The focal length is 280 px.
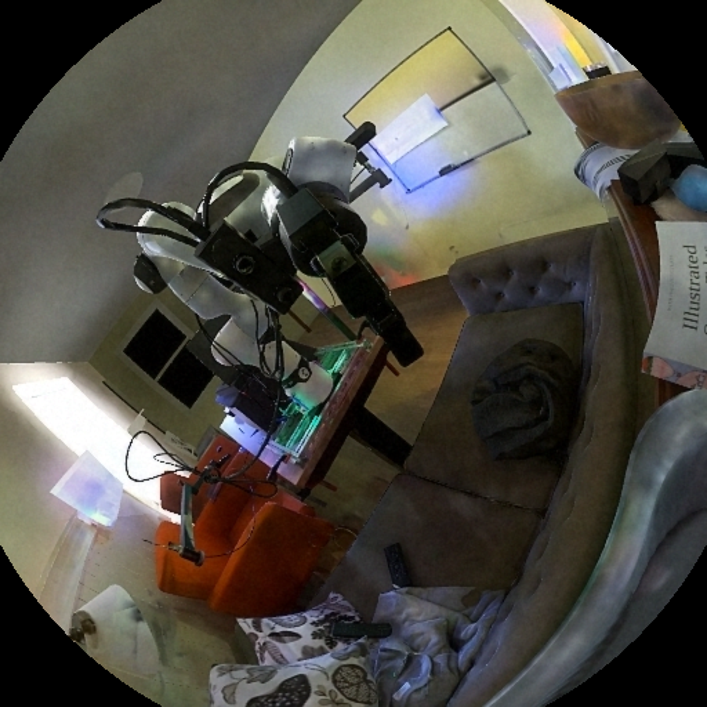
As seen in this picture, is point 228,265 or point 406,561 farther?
point 406,561

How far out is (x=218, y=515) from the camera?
4.308ft

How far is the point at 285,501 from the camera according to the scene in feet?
3.994

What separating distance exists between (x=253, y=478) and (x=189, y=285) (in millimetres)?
1318

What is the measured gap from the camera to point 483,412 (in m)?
0.764

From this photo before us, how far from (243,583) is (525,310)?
64.39 inches

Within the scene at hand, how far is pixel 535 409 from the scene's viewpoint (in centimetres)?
61.2

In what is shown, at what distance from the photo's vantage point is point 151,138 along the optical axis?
0.987 metres

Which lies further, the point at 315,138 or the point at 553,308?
the point at 553,308

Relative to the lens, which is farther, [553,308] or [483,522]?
[553,308]

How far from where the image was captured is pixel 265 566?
864mm

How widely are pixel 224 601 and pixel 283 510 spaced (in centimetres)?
50.5

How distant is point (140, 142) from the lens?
933mm

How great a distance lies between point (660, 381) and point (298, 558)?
1293 mm

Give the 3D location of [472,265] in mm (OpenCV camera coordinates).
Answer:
(504, -370, 1054)

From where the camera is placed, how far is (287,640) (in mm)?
446

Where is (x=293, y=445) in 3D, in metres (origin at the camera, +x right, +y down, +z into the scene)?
(-0.196, 0.300, 0.856)
